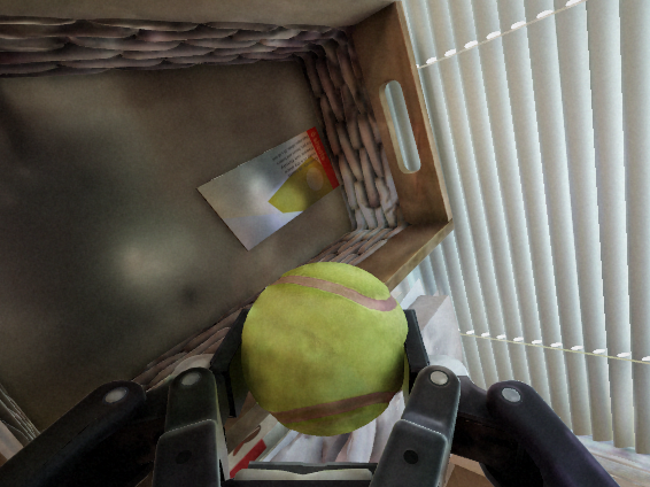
The breadth of the tennis ball is about 5 centimeters.
The flat rectangular card is roughly 6 centimeters across.
For the tennis ball versus the flat rectangular card, the deeper object is the flat rectangular card.
The real-world distance between the flat rectangular card near column 250, row 186 and the tennis ball near column 301, row 375 is approximately 21 centimeters.
